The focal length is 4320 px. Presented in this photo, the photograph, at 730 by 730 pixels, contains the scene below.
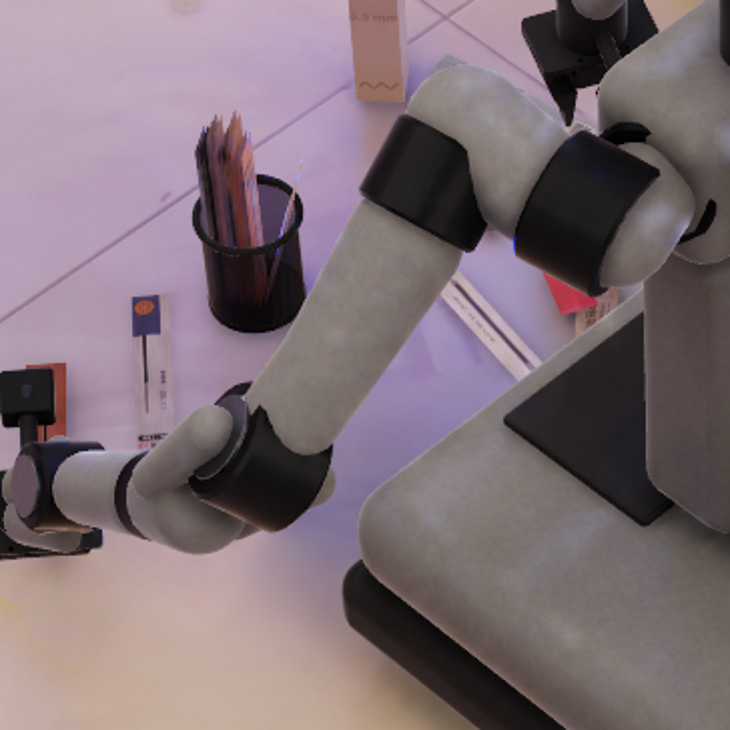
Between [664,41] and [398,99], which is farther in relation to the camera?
[398,99]

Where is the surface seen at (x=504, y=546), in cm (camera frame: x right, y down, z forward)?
(10.2, 13.2, 315.6)

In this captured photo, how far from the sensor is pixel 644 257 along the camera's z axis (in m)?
2.817

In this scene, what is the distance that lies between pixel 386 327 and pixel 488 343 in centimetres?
69.2

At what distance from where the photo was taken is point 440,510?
3.182 meters

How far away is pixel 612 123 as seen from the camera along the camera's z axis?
2875mm

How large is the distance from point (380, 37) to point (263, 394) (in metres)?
0.864

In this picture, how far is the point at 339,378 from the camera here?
2.862 meters

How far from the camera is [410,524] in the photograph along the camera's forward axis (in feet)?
10.433

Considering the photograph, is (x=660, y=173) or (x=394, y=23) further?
(x=394, y=23)

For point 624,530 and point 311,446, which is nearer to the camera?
point 311,446

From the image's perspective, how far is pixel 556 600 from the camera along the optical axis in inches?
122.79

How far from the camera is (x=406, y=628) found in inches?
127.12

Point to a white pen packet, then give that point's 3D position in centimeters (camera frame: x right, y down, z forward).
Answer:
[147, 402], at (-17.8, 3.0, 352.2)

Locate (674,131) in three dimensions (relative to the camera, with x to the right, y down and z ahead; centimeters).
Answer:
(20.3, -15.3, 283.8)

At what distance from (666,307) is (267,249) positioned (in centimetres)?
58.4

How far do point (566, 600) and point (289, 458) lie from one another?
1.072 ft

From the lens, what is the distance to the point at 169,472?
2.919 m
